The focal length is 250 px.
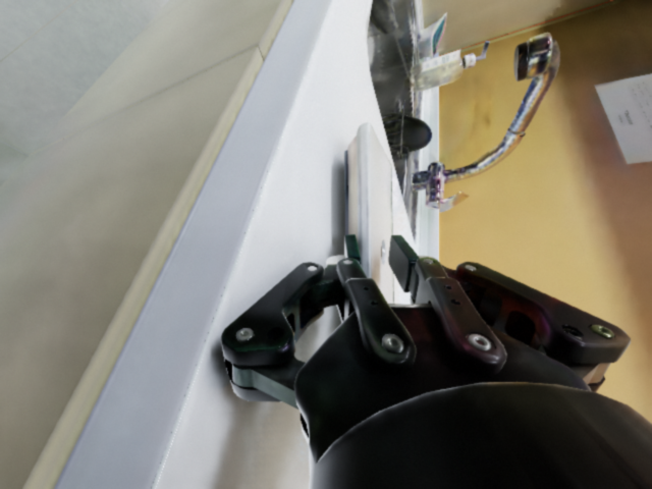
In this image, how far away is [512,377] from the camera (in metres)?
0.070

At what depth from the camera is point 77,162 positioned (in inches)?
12.69

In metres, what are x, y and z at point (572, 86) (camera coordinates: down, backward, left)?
(-0.483, -0.758, -0.751)

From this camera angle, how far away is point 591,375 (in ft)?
0.266

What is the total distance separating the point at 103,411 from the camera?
90 millimetres

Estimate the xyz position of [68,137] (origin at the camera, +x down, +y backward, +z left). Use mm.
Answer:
(-185, -428, 443)

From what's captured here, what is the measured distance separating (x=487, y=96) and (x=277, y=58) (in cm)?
100.0

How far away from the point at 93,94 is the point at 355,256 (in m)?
0.733

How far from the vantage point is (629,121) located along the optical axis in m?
0.646

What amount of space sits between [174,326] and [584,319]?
0.148m

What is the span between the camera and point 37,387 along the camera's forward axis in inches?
5.34

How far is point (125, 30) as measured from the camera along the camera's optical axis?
80.7 cm

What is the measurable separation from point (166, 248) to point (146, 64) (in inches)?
18.65

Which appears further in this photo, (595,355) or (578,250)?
(578,250)

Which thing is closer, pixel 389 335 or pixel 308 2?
pixel 389 335

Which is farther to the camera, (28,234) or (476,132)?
(476,132)

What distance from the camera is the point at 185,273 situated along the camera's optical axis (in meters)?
0.106
